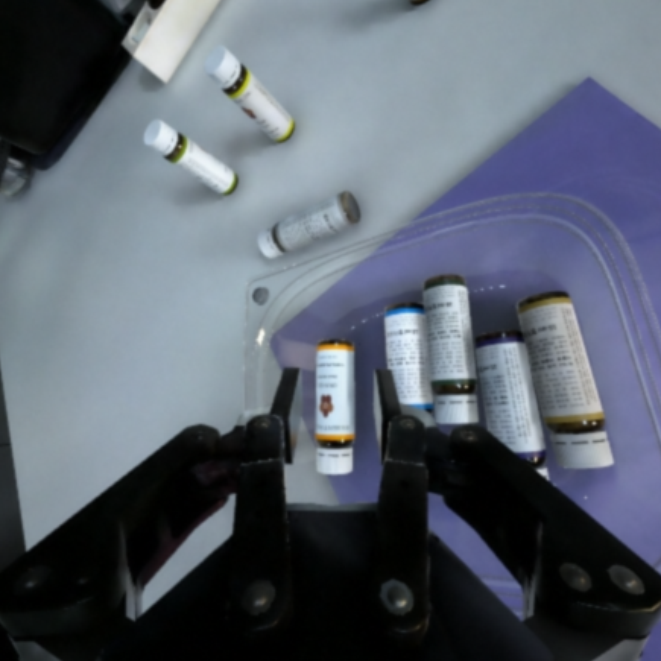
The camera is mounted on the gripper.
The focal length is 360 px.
> How far is the spot at pixel (324, 87) from where the picture was taken in mm?
~300 millimetres.
> Please report how much more distance separates the camera from the spot at pixel (237, 251) than from the white bottle near (558, 400). Use mm.
~163 millimetres.
> Give me the depth of the spot at pixel (426, 632). Use mm.
~67 millimetres.
> Which of these is closer to the viewer: the spot at pixel (173, 263) or the spot at pixel (464, 73)?
The spot at pixel (464, 73).
